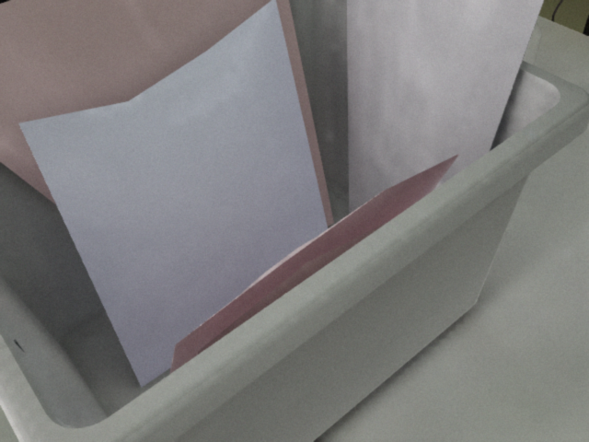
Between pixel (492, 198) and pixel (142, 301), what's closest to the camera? Pixel (492, 198)
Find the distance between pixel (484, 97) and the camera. 46 centimeters
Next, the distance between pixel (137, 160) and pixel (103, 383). 23 centimeters
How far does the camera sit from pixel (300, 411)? 43 centimeters
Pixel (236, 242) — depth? 52 centimeters
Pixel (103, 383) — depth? 55 centimeters
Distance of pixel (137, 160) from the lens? 44 centimeters
